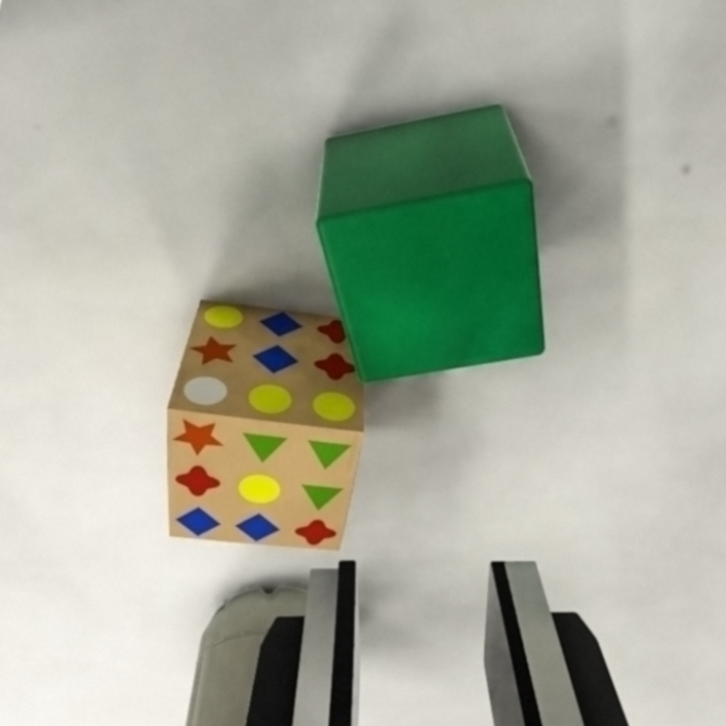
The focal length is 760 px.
Prompt: Answer this for the image: the patterned cube near 287,396 closer to the camera than the surface at 384,214? (Y/N)
Response: N.

Prompt: Answer this for the image: the surface at 503,506 closer to the camera than the green block near 473,287? (Y/N)
Response: N.

Prompt: Answer this for the image: the surface at 514,256 closer to the camera than the surface at 0,286? (Y/N)
Response: Y.

Prompt: Answer this for the image: the surface at 570,556 closer to the camera than the surface at 613,74? (Y/N)
Response: N.

Prompt: Please tell me the depth of the surface at 211,641 as seen from the camera. Answer in centimetres. Tell me briefly.
Response: About 32.2cm.

Prompt: What's the distance between the green block near 473,287 and the surface at 514,256? Answer in centimetres. Answer in a sentence.
Response: It's about 1.2cm.

Prompt: how far between the patterned cube near 287,396 and the surface at 0,286
Answer in centimetres. Tell me briefly.
Response: Roughly 10.3cm.

